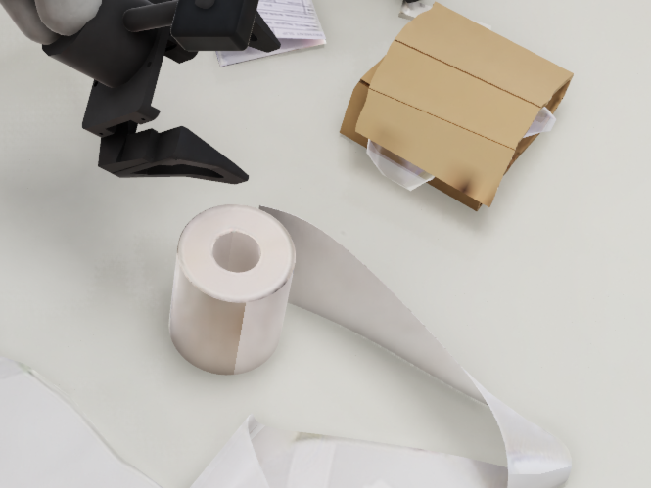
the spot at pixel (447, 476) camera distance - 1.32 m.
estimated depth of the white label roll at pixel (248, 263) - 1.33 m.
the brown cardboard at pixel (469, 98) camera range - 1.42 m.
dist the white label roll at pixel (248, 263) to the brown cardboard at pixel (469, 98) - 0.20 m.
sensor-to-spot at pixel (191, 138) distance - 1.25 m.
